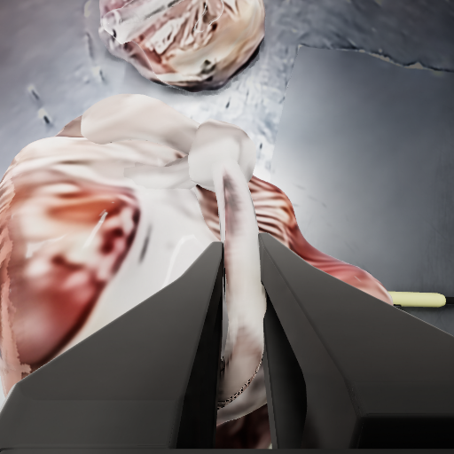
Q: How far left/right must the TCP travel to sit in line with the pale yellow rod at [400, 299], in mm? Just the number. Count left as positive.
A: -123
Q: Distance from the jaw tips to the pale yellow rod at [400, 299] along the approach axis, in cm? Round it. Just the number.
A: 13
